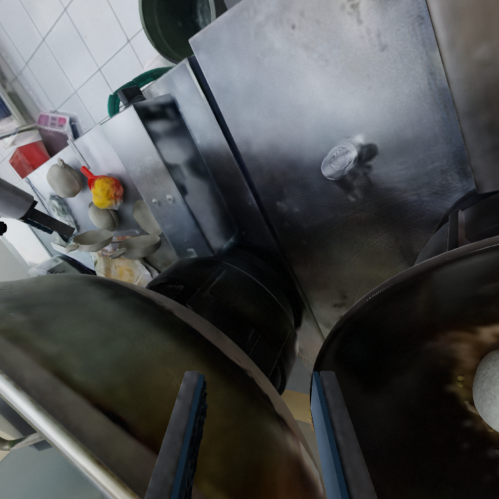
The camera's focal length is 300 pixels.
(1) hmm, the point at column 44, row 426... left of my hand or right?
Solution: That's left.
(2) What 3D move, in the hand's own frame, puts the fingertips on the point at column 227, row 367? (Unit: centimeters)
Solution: The gripper should go 2.7 centimeters left, 9.4 centimeters down and 11.3 centimeters forward.
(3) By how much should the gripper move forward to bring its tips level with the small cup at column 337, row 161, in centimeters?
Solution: Still 26.9 centimeters.
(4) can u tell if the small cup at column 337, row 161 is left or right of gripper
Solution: Right, judging by the image.
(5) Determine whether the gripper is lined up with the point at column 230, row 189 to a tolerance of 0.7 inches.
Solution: nope
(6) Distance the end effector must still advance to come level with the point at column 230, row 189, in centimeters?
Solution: 37.5 centimeters more.
